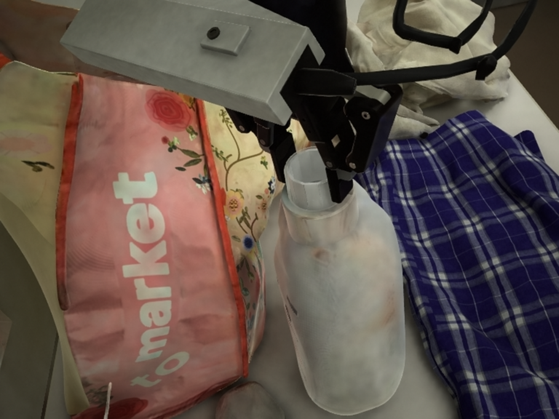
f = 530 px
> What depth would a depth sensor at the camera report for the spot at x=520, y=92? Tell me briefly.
About 87.9 centimetres from the camera.
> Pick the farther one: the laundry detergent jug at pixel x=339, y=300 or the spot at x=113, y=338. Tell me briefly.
Looks like the spot at x=113, y=338.
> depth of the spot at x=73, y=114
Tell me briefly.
That's 41.4 centimetres.
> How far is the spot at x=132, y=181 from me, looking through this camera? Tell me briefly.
Its depth is about 51.8 centimetres.
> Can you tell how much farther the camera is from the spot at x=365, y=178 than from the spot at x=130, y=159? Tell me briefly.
That's about 24.9 centimetres.
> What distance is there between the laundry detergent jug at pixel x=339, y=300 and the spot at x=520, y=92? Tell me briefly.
Somewhere around 63.5 centimetres.
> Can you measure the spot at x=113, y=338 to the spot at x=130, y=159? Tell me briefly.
17.1 centimetres or so.
